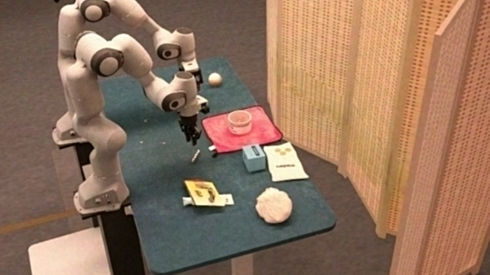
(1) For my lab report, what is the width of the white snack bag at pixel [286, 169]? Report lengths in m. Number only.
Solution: 0.13
